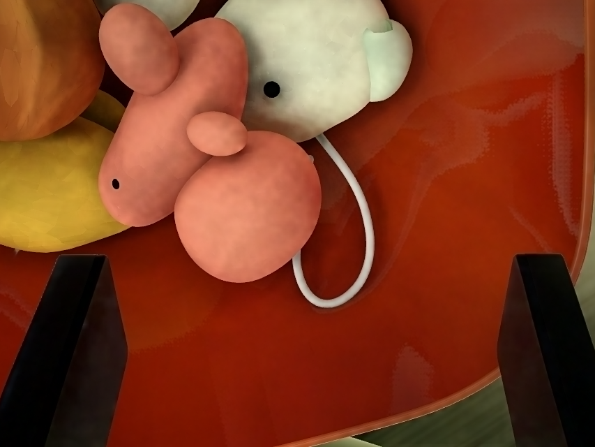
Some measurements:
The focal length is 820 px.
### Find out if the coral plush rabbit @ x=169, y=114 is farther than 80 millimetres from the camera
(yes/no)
yes

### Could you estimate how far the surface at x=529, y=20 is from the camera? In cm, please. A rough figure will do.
It's about 16 centimetres away.

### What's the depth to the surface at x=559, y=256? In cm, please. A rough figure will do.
The depth is 11 centimetres.

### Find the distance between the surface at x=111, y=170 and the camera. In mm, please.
178 millimetres, roughly.

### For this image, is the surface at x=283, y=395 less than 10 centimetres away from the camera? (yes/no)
no

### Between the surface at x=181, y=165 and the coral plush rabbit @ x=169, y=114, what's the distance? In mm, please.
Best guess: 11 millimetres.

